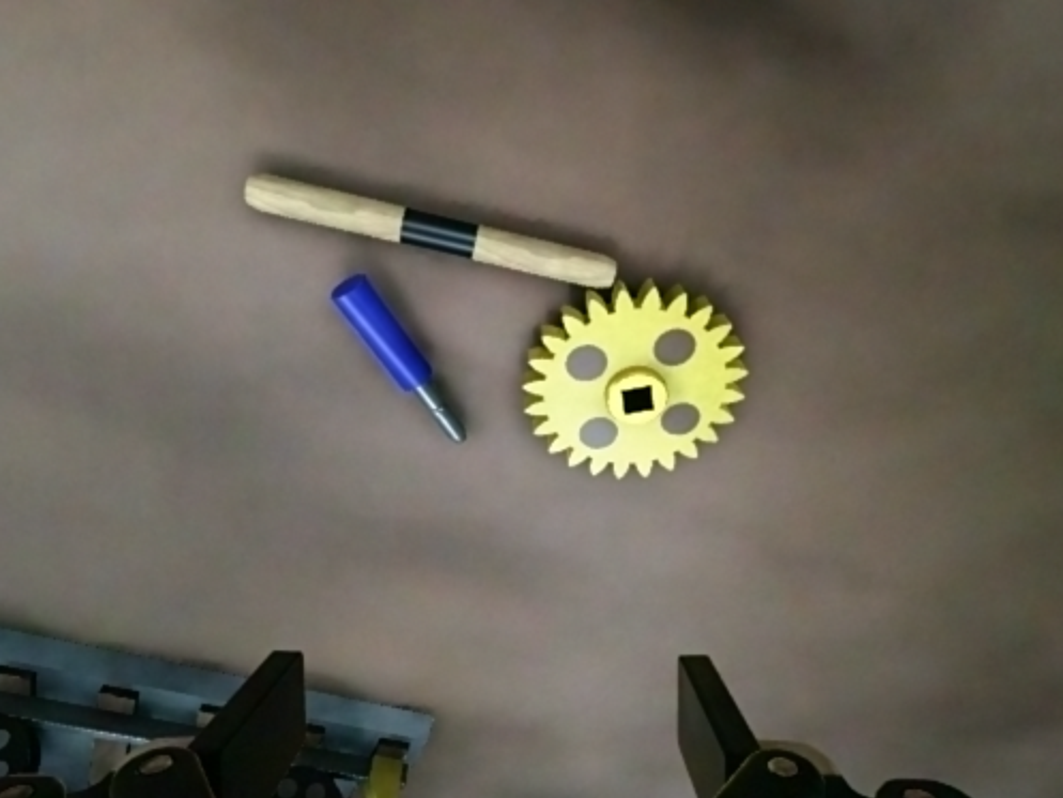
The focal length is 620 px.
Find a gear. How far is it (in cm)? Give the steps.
Location: (604, 396)
Edge pixels: (524, 387), (746, 369)
Span in pixels = sqrt((746 - 524)^2 + (387 - 369)^2) = 223 px
True span: about 7.4 cm
Depth = focal length * true span / span in pixels = 620 * 7.4 / 223 = 20.6 cm
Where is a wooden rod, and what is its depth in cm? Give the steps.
Location: (510, 244)
Edge pixels: (246, 188), (613, 275)
Span in pixels = sqrt((613 - 246)^2 + (275 - 188)^2) = 377 px
True span: about 10.8 cm
Depth = focal length * true span / span in pixels = 620 * 10.8 / 377 = 17.8 cm
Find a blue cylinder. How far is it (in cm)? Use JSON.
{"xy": [386, 336], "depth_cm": 19.4}
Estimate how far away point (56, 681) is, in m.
0.285
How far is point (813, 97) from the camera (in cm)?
17.5
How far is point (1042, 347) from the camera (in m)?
0.221
